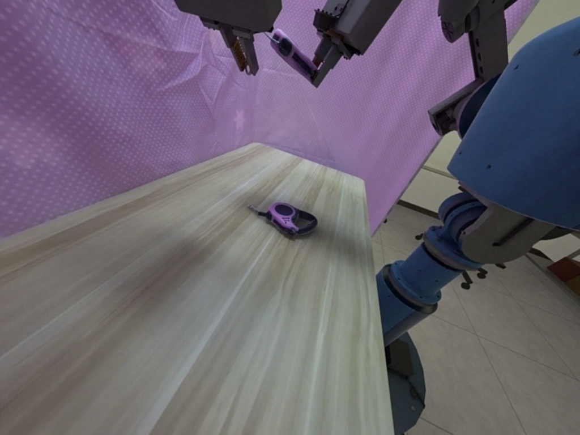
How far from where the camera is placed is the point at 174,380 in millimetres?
197

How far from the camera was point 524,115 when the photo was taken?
10.16 inches

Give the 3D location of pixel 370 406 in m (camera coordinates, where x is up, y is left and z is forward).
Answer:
(-0.231, -0.099, 0.219)

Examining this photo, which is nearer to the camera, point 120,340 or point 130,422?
point 130,422

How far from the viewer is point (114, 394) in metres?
0.18

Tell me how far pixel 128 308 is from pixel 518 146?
1.929 ft

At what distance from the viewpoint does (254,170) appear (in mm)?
670

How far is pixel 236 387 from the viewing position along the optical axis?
20.4cm

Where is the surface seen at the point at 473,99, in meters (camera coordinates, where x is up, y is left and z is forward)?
(0.275, -0.427, 0.416)

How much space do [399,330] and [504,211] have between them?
411 mm

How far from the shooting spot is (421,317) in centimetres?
47.9

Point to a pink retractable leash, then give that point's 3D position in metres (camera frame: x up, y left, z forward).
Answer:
(296, 56), at (0.294, -0.012, 0.327)

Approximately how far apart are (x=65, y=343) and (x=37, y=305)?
0.232 ft

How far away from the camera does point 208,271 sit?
30.8 cm

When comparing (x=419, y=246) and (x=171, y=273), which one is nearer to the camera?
(x=171, y=273)

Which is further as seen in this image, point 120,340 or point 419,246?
point 419,246

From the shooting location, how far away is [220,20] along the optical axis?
0.717 ft

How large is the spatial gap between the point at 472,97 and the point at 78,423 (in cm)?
81.2
